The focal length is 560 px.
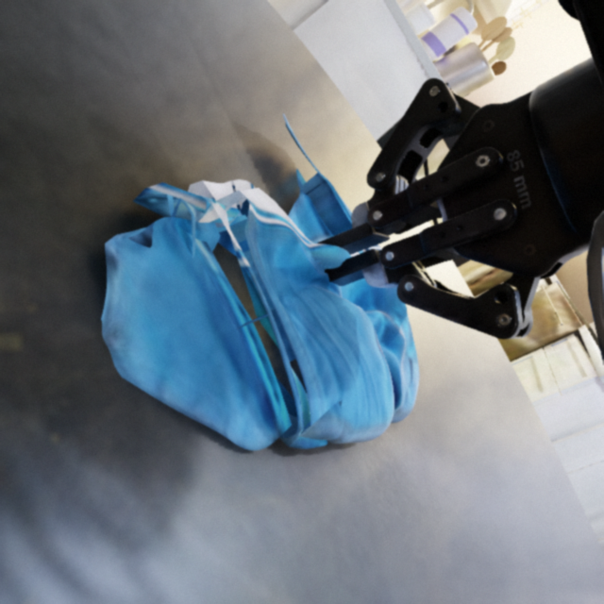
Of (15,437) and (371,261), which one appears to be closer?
(15,437)

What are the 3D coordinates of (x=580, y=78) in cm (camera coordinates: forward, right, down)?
(21.2, 10.5, -8.4)

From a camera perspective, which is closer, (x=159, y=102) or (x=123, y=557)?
(x=123, y=557)

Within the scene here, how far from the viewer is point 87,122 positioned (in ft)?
0.774

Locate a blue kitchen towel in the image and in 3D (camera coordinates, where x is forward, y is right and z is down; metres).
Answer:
[347,398], at (0.248, 0.020, 0.043)

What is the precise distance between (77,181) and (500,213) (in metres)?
0.174

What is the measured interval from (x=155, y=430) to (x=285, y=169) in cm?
29.1

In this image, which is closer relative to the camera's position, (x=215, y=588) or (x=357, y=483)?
(x=215, y=588)

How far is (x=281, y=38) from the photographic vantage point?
2.186ft

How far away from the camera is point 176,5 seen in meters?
0.404

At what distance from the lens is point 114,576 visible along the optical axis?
0.145 metres

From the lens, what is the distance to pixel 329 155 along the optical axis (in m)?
0.582

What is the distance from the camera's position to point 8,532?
0.128 m

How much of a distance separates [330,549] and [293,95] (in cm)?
46.1

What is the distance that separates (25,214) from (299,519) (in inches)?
5.98

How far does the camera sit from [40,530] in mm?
135

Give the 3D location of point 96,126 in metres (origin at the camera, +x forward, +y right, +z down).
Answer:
(0.240, -0.088, -0.075)

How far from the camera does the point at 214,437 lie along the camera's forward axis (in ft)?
0.677
